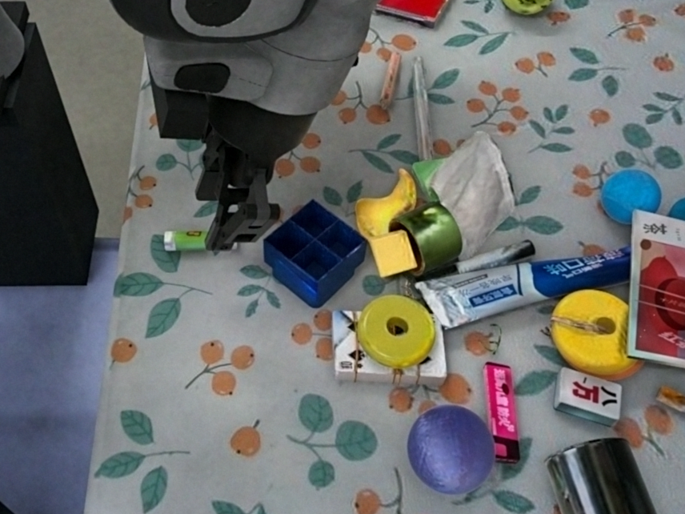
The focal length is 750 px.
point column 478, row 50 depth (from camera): 87.1 cm.
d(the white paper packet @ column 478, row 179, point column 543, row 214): 7.3 cm.
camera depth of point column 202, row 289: 67.7 cm.
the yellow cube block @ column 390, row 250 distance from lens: 66.5 cm.
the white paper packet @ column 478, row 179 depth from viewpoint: 74.1 cm.
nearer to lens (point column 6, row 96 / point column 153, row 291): Point column 153, row 291.
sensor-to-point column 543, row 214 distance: 74.9 cm.
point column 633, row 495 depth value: 54.4 cm.
